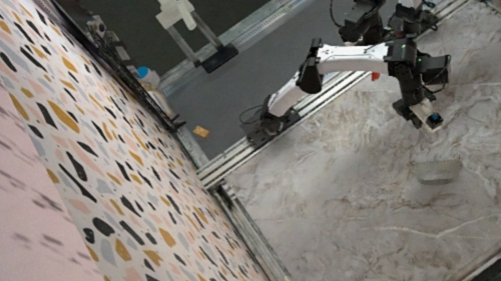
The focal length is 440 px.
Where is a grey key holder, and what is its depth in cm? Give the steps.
Pixel: (419, 167)
Endpoints: (416, 175), (462, 167)
Size in pixels = sqrt((462 - 416)^2 + (175 - 167)^2) = 47 px
Physical size ≈ 13.9 cm
Distance = focal length * physical size / size in pixels = 440 * 13.9 / 47 = 130.1 cm
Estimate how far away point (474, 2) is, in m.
1.557
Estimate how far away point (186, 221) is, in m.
0.953
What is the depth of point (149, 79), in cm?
170.9
